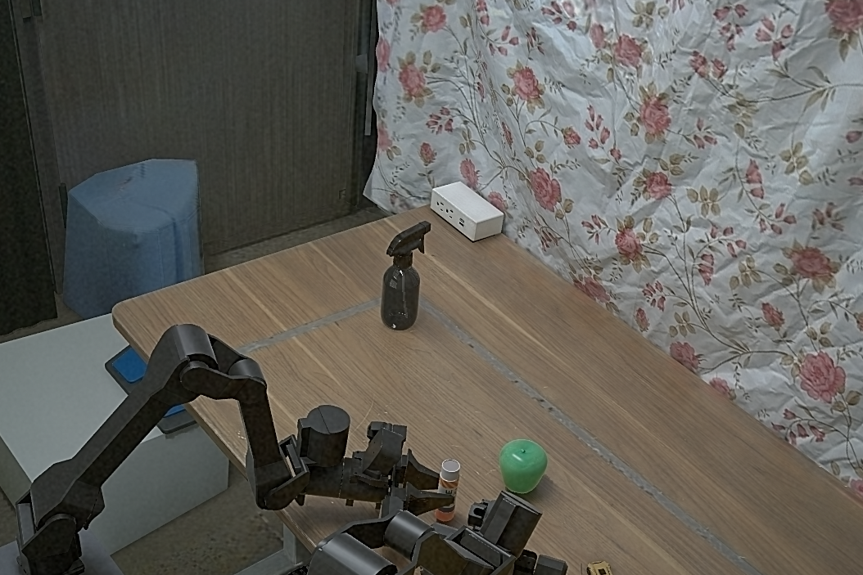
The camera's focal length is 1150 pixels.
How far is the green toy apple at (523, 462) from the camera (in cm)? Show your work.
Physical size ~ 7.8 cm
Opposite edges: (523, 439), (523, 493)
Size in the image = 493 - 439 = 54 px
Distance from the camera = focal length * physical size / size in the image = 1150 * 7.8 / 54 = 166.1 cm
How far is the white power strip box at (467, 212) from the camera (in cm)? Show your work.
Physical size ~ 15.3 cm
Opposite edges: (434, 188), (496, 234)
Size in the image = sqrt((496 - 434)**2 + (234 - 188)**2) = 77 px
Distance from the camera = focal length * physical size / size in the image = 1150 * 15.3 / 77 = 228.5 cm
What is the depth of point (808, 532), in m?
1.692
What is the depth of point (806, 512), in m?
1.724
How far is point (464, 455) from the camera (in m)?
1.738
